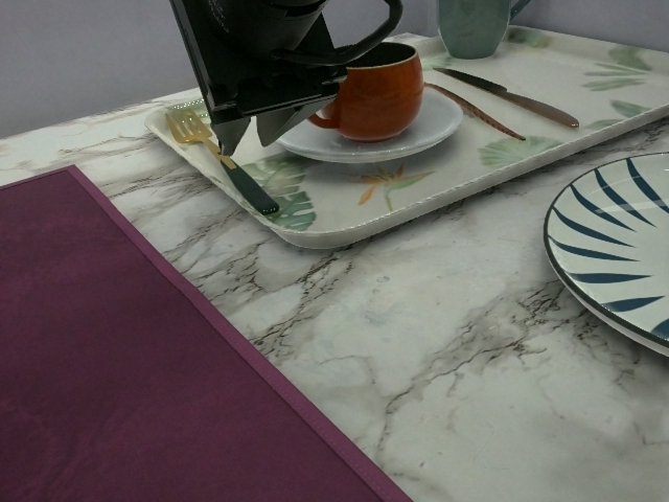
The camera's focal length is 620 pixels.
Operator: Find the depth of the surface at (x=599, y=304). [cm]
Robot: 26.9cm
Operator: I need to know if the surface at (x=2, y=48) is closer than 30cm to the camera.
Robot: no
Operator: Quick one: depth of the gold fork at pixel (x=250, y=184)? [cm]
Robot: 43.6cm
